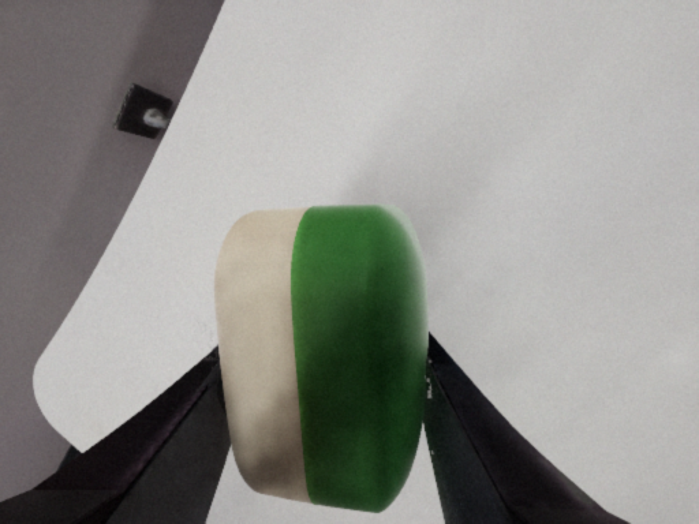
**Question:** Is the spot at pixel (105,158) or is the spot at pixel (286,186) the farther one from the camera?
**Answer:** The spot at pixel (105,158).

**Question:** How far from the camera would you say the spot at pixel (447,243) is? Round it.
**Answer:** 0.18 m.

**Question:** Work out how far the spot at pixel (200,292) is from the camera's viewpoint. Round it.
**Answer:** 0.23 m.

**Question:** What margin of depth does the spot at pixel (51,450) have over the spot at pixel (372,73)? Round it.
**Answer:** 0.94 m.

**Question:** From the spot at pixel (372,73), how far is the spot at pixel (447,243)? Round it.
**Answer:** 0.11 m.

**Question:** What's the distance from my viewpoint to the spot at pixel (384,283)? Round it.
**Answer:** 0.07 m.

**Question:** Checking: how far is the spot at pixel (384,283) from the spot at pixel (286,186)? Round it.
**Answer:** 0.15 m.

